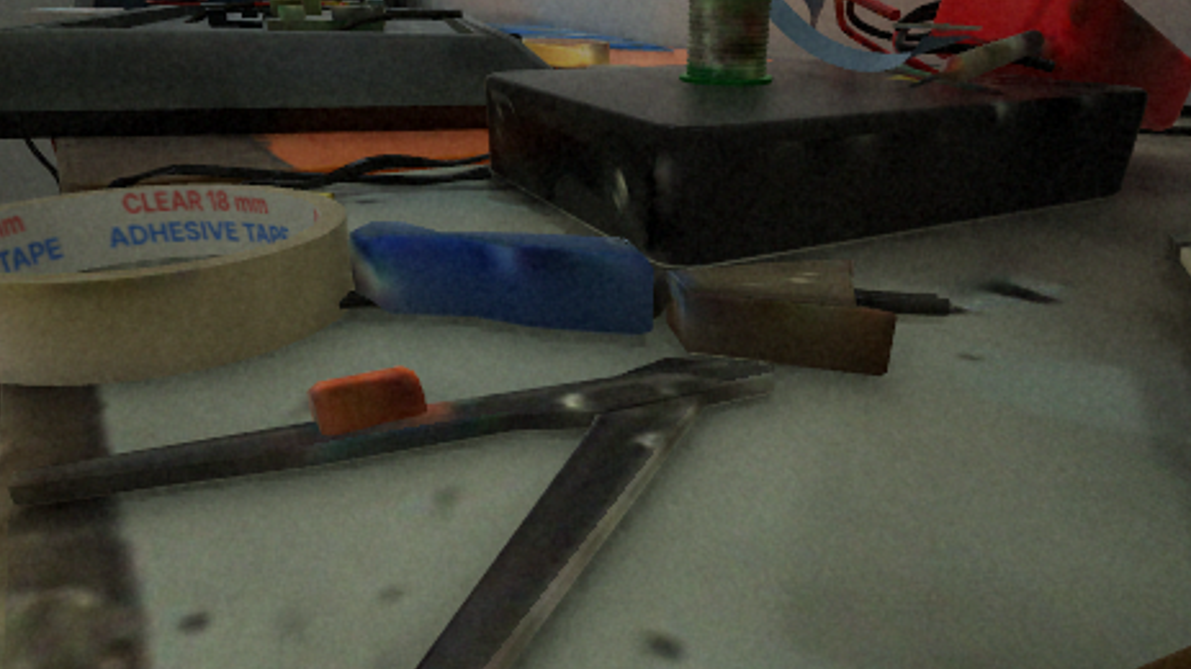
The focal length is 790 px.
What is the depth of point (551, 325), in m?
0.17
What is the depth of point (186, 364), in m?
0.15
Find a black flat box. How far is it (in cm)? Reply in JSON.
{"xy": [644, 186], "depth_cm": 20.5}
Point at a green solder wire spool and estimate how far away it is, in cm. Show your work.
Position in the image: (726, 24)
Edges: (689, 36), (768, 40)
Apparent span = √((768 − 689)² + (40 − 36)²) = 79 px
Physical span ≈ 2.8 cm
Depth = focal length × physical span ÷ apparent span = 790 × 2.8 ÷ 79 = 28.0 cm
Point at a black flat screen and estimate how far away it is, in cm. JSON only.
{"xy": [122, 91], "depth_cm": 36.0}
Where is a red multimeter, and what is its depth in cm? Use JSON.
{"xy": [1048, 11], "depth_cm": 28.7}
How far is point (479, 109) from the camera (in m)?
0.40
